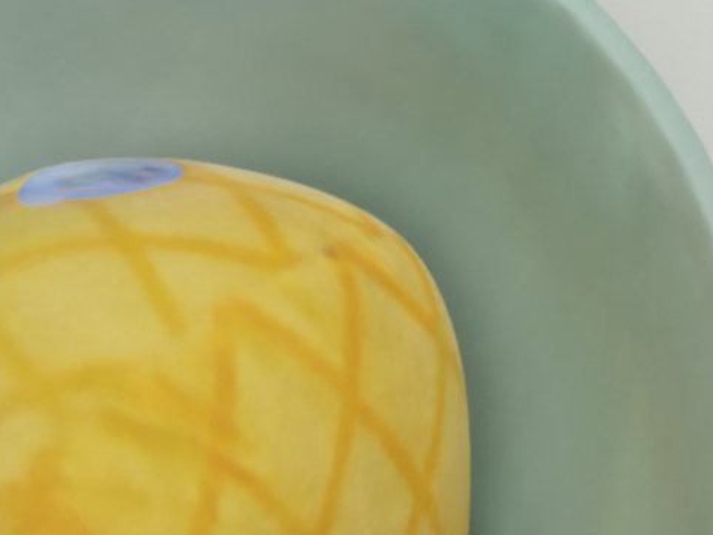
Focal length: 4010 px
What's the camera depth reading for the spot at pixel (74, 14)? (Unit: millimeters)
522 mm
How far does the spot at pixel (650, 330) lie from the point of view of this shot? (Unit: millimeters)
490 mm
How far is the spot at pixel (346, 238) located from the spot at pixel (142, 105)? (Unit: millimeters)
56 mm
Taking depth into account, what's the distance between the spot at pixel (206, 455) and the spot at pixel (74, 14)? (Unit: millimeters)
85 mm
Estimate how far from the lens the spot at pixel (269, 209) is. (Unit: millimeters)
486 mm
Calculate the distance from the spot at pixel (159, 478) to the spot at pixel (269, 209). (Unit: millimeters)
45 mm
